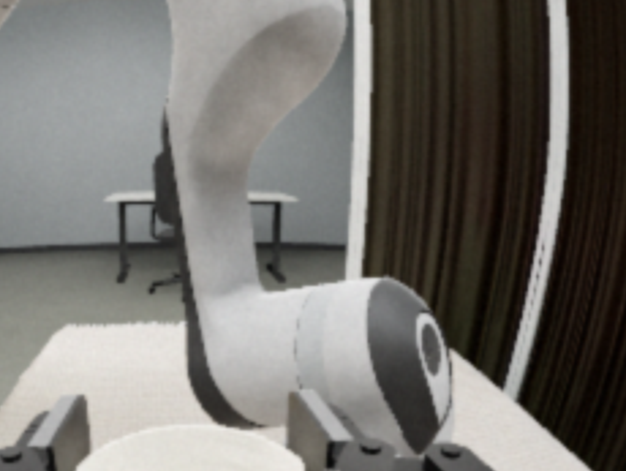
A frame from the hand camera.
Question: Is point <180, 450> at less than 0.09 m from the camera? Answer yes or no.
Answer: no

Question: Which of point <586, 230> and point <583, 469> is at the greater distance from the camera?
Answer: point <586, 230>

Question: Point <123, 387> closer than 0.3 m to the lens? Answer yes or no.
Answer: no

Question: Say which is more distant from the camera: point <17, 466> or point <246, 303>.
Answer: point <246, 303>

Question: Please tell me the depth of point <499, 371> as seen from the camera.
Answer: 1.077 m

Question: Give the 3D distance separating point <180, 450> and point <586, 230>.
Answer: 0.979 m

Question: Estimate, in the real 3D scene, the distance from point <123, 387> to point <17, 466>.
Answer: 0.578 m

